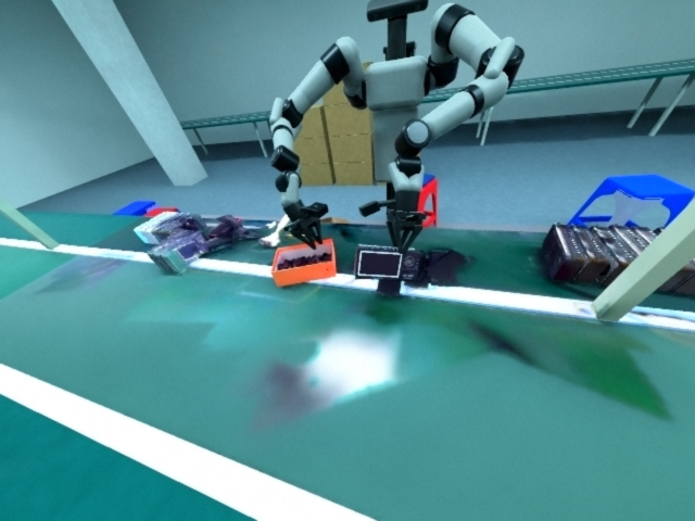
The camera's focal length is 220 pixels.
### Guess how far the point at x=444, y=35 is from the lens.
Options: 0.293m | 0.606m | 0.421m
0.606m

### The beige-grey post at x=632, y=281 or the point at x=530, y=471, farther from camera?
Options: the beige-grey post at x=632, y=281 | the point at x=530, y=471
the beige-grey post at x=632, y=281

### From the camera's point of view, which is nearer: the point at x=124, y=360 or the point at x=298, y=375?
Options: the point at x=124, y=360 | the point at x=298, y=375
the point at x=298, y=375

### In this image, is the point at x=229, y=392 over 1.1m away from the camera?
Options: Yes | No
No

### Range to the point at x=333, y=510?
Options: 0.198m | 0.318m
0.318m

